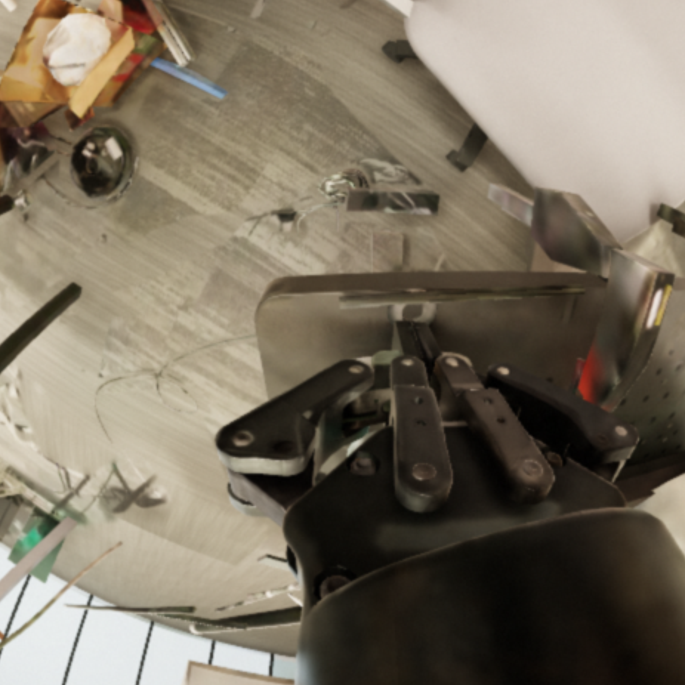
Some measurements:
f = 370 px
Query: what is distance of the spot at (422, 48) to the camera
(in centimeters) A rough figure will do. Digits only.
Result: 28
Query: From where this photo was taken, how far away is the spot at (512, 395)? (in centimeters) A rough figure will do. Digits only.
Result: 11
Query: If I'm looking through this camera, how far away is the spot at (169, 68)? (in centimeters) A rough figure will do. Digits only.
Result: 65
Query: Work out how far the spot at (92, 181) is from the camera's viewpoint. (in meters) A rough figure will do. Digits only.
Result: 0.75
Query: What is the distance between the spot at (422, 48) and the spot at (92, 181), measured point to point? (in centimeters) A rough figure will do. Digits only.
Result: 89
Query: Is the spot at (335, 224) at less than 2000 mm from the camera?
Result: yes
